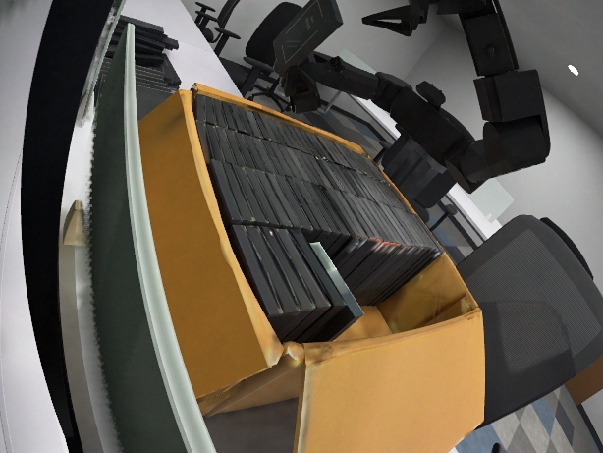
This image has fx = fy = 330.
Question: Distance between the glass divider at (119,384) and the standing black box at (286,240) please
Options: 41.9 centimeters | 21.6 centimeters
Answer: 21.6 centimeters

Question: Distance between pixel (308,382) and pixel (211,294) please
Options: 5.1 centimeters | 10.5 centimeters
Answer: 10.5 centimeters

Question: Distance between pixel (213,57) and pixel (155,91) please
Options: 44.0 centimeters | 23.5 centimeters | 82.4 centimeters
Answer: 82.4 centimeters

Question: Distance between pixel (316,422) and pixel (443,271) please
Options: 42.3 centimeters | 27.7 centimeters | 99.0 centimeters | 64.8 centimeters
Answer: 42.3 centimeters

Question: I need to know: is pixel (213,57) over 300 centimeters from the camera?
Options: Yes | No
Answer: No

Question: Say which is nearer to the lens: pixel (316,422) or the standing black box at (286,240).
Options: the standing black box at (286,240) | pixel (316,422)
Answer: pixel (316,422)

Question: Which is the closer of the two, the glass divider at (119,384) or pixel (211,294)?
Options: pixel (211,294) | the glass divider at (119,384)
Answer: the glass divider at (119,384)

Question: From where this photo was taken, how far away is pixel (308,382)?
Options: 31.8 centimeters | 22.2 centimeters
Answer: 22.2 centimeters

